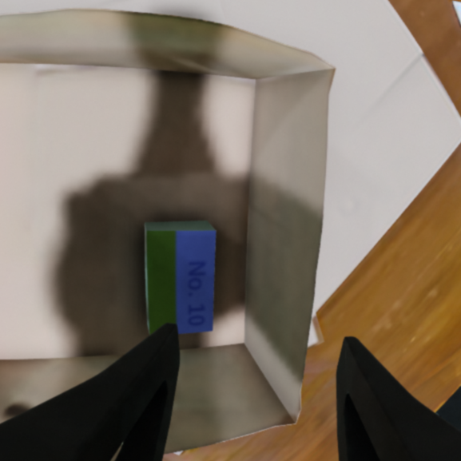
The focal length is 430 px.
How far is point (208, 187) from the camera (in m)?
0.203
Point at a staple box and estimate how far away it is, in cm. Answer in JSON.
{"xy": [184, 260], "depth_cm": 18.8}
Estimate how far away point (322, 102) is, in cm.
14.5
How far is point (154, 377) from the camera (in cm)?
8.2
